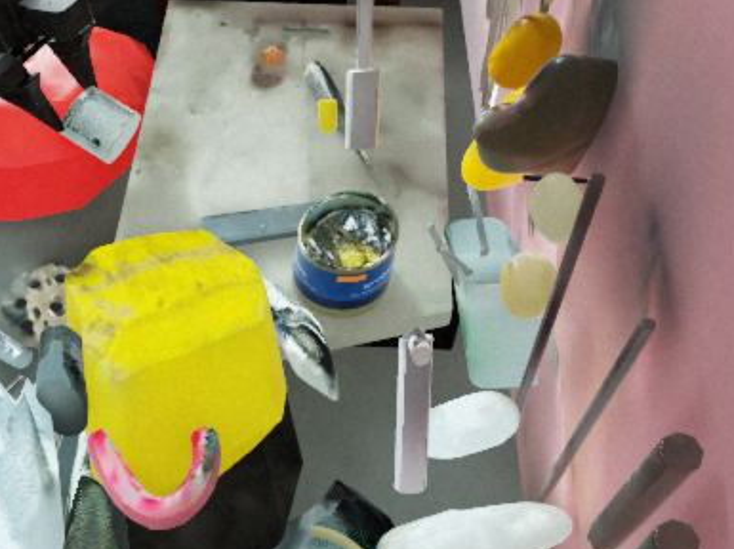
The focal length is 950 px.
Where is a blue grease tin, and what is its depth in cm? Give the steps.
Location: (359, 241)
Opposite edges: (334, 317), (354, 190)
Span in pixels = √((354 − 334)² + (317 − 190)²) = 129 px
Physical span ≈ 12.4 cm
Depth = focal length × physical span / span in pixels = 950 × 12.4 / 129 = 91.3 cm
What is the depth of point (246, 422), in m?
0.82
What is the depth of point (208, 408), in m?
0.81
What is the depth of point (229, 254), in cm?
91.1
